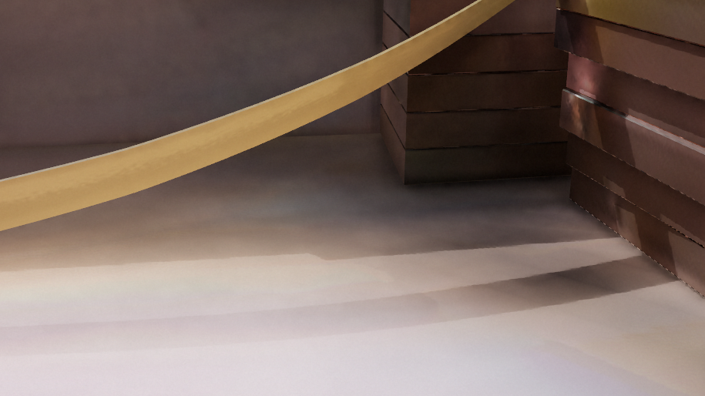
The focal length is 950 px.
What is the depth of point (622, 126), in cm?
40.1
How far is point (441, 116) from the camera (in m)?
0.49
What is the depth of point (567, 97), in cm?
45.2
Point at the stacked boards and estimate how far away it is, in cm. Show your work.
Position in the image: (431, 93)
Opposite edges: (478, 72), (478, 109)
Apparent span = 109 - 72 = 37 px
Actual span ≈ 1.9 cm
Distance = focal length × actual span / apparent span = 950 × 1.9 / 37 = 48.8 cm
